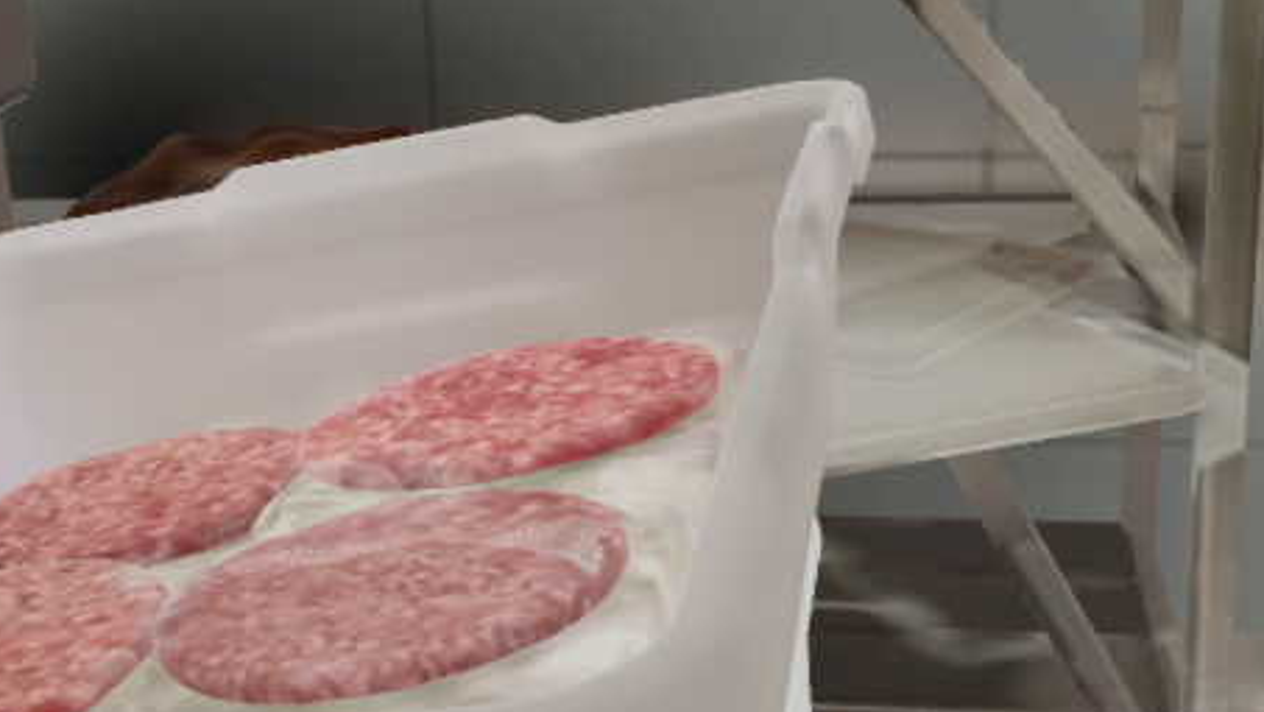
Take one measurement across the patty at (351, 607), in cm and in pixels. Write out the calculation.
Physical size: about 14.1 cm
Edges: (159, 664), (623, 527)
Apparent size = sqrt((623 - 159)^2 + (664 - 527)^2) = 484 px
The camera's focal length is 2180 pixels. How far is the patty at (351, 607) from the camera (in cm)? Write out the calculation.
Depth = focal length * physical size / apparent size = 2180 * 14.1 / 484 = 63.5 cm
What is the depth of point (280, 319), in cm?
90.5
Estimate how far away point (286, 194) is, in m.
0.90
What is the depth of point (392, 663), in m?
0.59
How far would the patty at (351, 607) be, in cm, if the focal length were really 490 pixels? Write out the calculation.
Depth = focal length * physical size / apparent size = 490 * 14.1 / 484 = 14.3 cm
